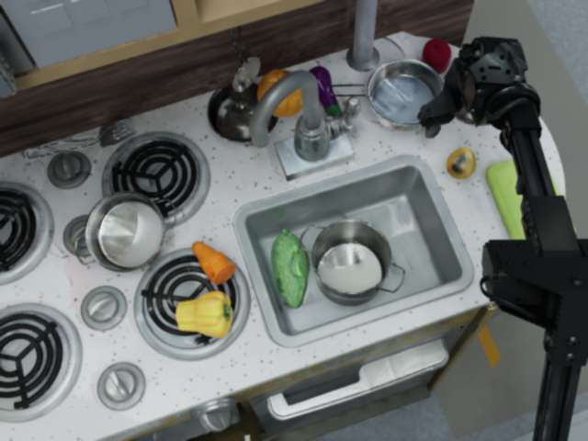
If I'm looking through this camera, how far away is the silver pan at pixel (397,99)? Answer in m.
approx. 0.981 m

How far should the jaws open to grab the pot at pixel (344,262)? Answer in m.
approx. 0.100 m

Which of these is closer to the viewer: the oven knob at pixel (215,417) or the tap spout at pixel (265,109)?
the tap spout

